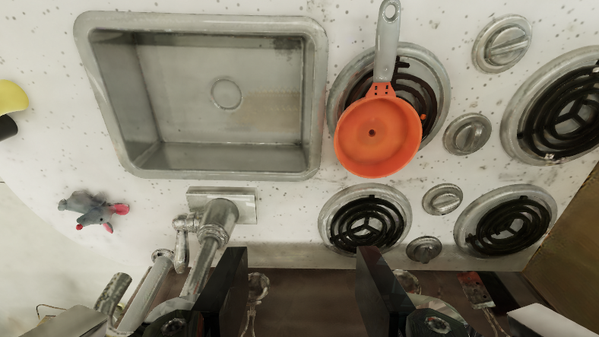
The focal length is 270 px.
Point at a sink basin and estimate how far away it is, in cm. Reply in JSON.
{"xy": [149, 102], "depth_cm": 36.4}
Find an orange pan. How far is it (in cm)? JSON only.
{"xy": [372, 147], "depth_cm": 30.3}
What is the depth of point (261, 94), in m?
0.360
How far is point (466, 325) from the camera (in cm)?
6.3
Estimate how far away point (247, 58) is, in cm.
33.7
